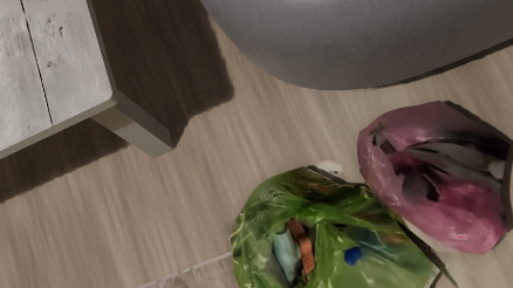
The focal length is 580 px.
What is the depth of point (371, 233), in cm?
71.7
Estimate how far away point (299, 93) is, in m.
0.832
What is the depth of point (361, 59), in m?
0.648
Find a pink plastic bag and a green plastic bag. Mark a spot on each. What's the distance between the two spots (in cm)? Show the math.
Pink plastic bag: at (428, 171), depth ≈ 68.3 cm
Green plastic bag: at (289, 234), depth ≈ 74.4 cm
Gap across the image ≈ 17.3 cm
Depth gap = 74.4 - 68.3 = 6.1 cm
Distance = √(gap across the image² + depth gap²) = √(17.3² + 6.1²) = 18.3 cm
